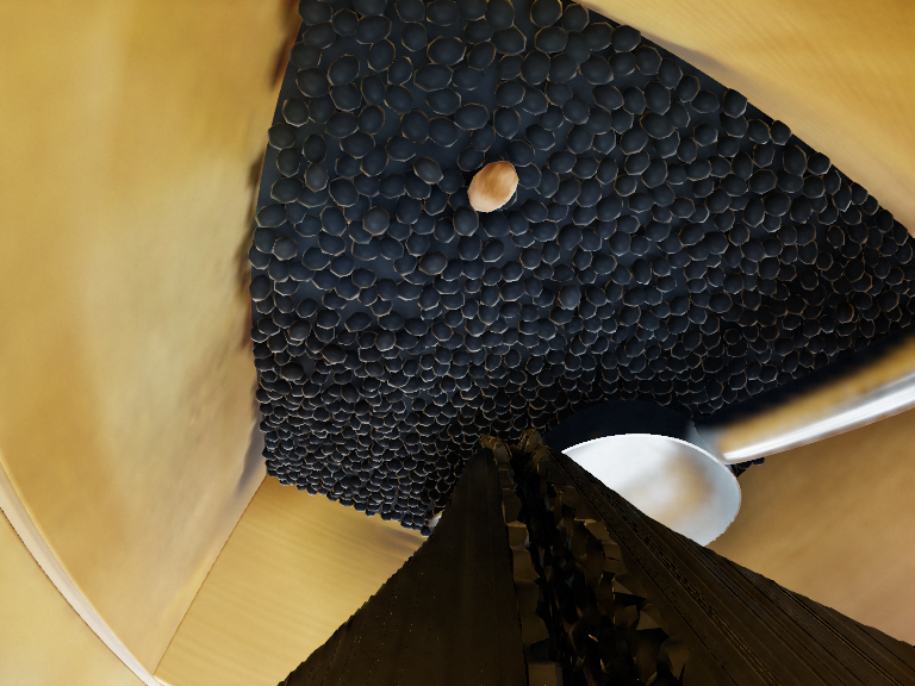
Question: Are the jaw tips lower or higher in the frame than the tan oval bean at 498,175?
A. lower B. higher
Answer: A

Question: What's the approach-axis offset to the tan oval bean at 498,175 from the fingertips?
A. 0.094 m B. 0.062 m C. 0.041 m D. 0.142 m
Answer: B

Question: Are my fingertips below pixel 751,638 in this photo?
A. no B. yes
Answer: A

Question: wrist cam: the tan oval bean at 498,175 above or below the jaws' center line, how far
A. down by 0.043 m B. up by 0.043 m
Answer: B

